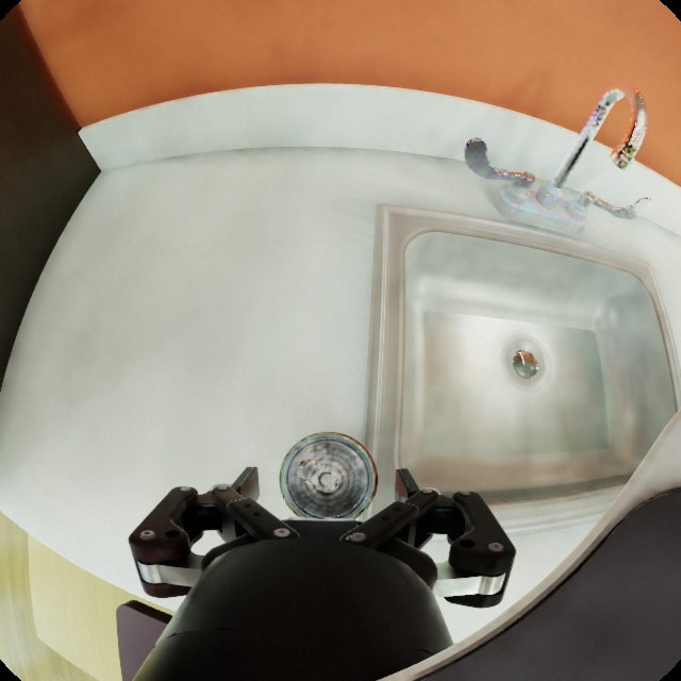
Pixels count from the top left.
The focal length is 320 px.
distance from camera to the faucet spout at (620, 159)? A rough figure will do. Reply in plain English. In this image, the depth of the faucet spout at (620, 159) is roughly 7 in.
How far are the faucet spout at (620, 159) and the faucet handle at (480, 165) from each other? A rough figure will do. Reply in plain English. A string stretched from the faucet spout at (620, 159) to the faucet handle at (480, 165) would measure 6 in.
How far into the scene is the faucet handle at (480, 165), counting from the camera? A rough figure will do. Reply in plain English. The distance between the lens and the faucet handle at (480, 165) is 12 in.
